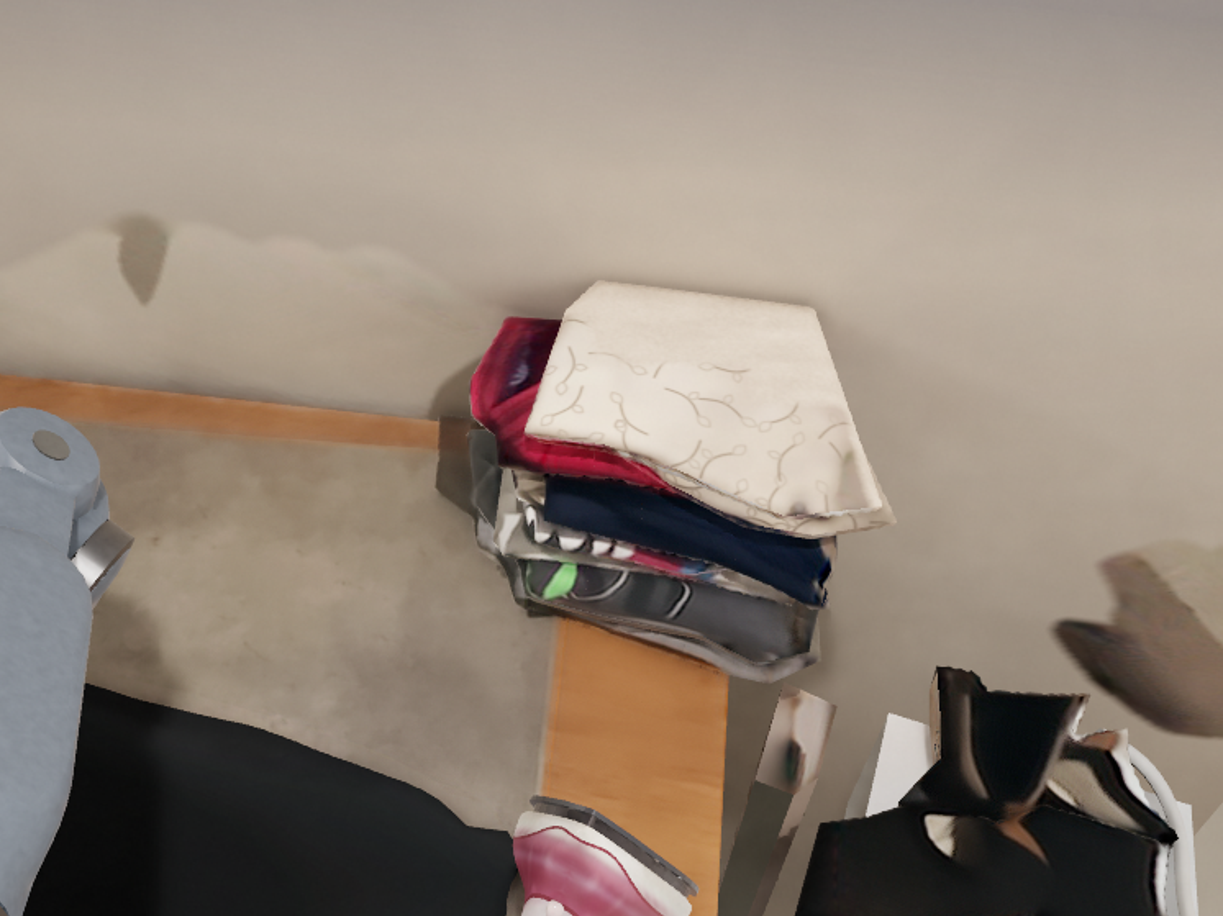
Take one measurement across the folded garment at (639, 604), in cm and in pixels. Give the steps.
Real span: about 19.0 cm
Endpoints: (523, 582), (811, 639)
Span in the image = sqrt((811 - 523)^2 + (639 - 582)^2) = 294 px
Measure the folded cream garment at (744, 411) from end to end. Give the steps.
Real span: about 19.4 cm
Endpoints: (542, 378), (855, 430)
Span in the image = sqrt((855 - 542)^2 + (430 - 378)^2) = 317 px
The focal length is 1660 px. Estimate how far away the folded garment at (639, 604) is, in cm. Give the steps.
Distance from the camera = focal length * real span / span in the image = 1660 * 19.0 / 294 = 107.3 cm
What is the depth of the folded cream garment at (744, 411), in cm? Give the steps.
Distance from the camera = focal length * real span / span in the image = 1660 * 19.4 / 317 = 101.6 cm
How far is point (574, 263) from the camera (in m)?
1.067
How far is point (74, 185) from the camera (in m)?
1.065
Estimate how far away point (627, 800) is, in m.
1.055
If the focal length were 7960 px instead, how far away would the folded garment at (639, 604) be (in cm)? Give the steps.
Distance from the camera = focal length * real span / span in the image = 7960 * 19.0 / 294 = 514.4 cm
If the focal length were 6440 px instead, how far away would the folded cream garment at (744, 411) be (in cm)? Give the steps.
Distance from the camera = focal length * real span / span in the image = 6440 * 19.4 / 317 = 394.1 cm
